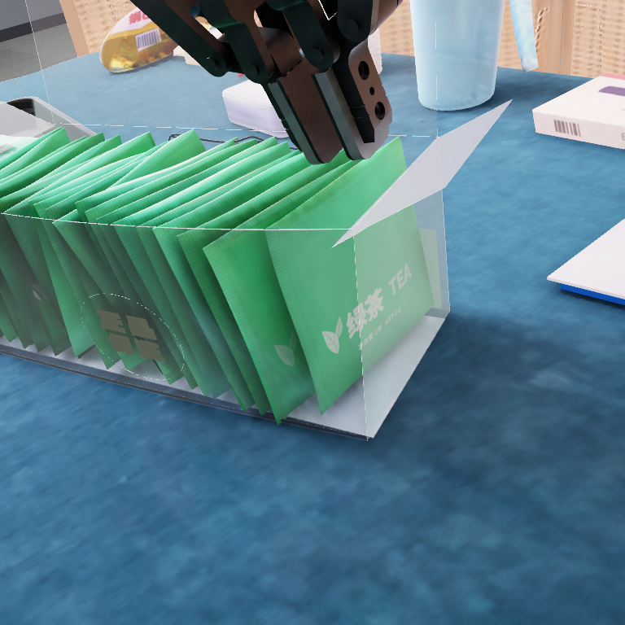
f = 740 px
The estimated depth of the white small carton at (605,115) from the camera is 50 cm.
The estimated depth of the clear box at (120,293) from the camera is 32 cm.
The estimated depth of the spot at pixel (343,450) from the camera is 30 cm.
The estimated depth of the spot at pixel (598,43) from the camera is 131 cm.
